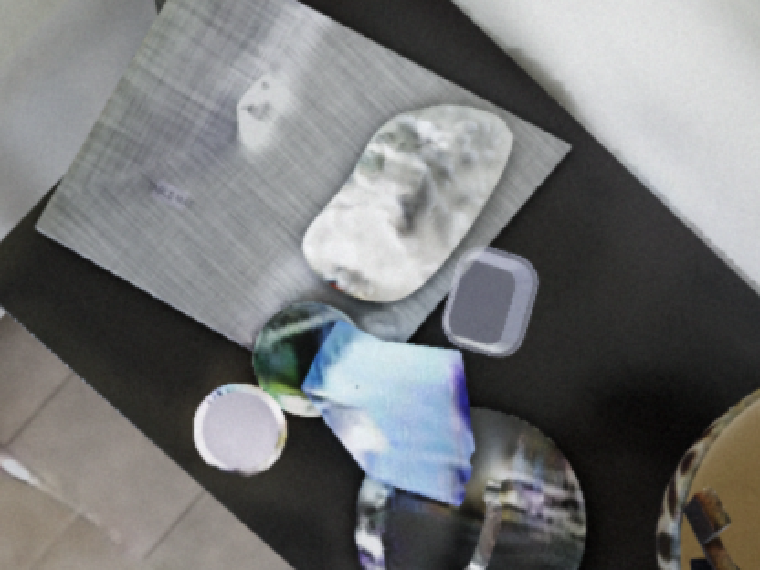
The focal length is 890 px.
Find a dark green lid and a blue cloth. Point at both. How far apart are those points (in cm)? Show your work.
Dark green lid: pixel (285, 360), depth ≈ 80.8 cm
Blue cloth: pixel (411, 439), depth ≈ 80.9 cm
Gap across the image ≈ 13.6 cm
Depth gap = 80.9 − 80.8 = 0.1 cm
Straight-line distance = √(gap across the image² + depth gap²) = √(13.6² + 0.1²) = 13.6 cm
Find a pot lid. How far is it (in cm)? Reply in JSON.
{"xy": [528, 563], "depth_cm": 81.4}
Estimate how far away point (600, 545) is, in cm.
84.9
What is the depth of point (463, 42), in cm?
85.7
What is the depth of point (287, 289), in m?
0.82
